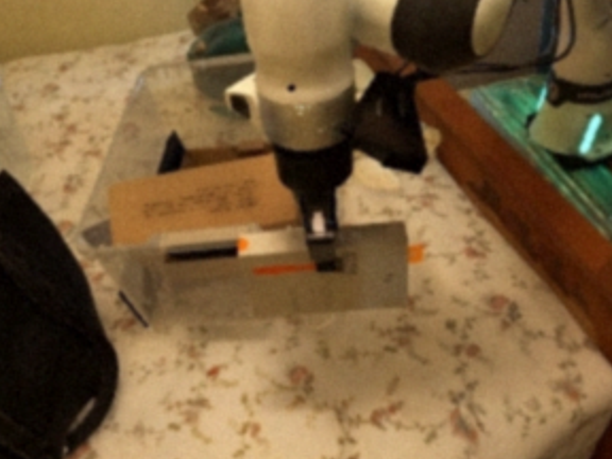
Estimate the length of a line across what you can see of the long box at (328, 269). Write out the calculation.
Physical span ~ 20.4 cm
Endpoints: (244, 276), (416, 263)
Apparent span = sqrt((416 - 244)**2 + (276 - 263)**2) = 172 px
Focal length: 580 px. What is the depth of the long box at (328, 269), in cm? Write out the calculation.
Distance from the camera = focal length * physical span / apparent span = 580 * 20.4 / 172 = 68.8 cm
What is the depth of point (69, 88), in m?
1.651
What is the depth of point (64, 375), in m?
0.877
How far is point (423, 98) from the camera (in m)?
1.267
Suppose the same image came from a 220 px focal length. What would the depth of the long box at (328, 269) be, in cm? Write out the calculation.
Distance from the camera = focal length * physical span / apparent span = 220 * 20.4 / 172 = 26.1 cm
